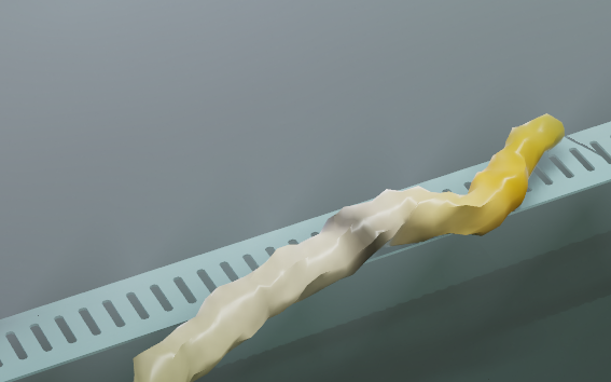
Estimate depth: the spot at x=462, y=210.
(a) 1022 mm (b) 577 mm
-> (a)
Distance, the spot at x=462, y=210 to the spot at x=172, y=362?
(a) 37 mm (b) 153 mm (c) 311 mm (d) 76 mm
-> (b)
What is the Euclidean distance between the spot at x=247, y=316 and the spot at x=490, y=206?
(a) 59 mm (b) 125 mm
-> (b)
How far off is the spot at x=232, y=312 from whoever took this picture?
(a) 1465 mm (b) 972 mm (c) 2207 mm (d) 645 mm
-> (b)
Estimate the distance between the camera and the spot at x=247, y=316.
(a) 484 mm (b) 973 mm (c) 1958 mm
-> (b)
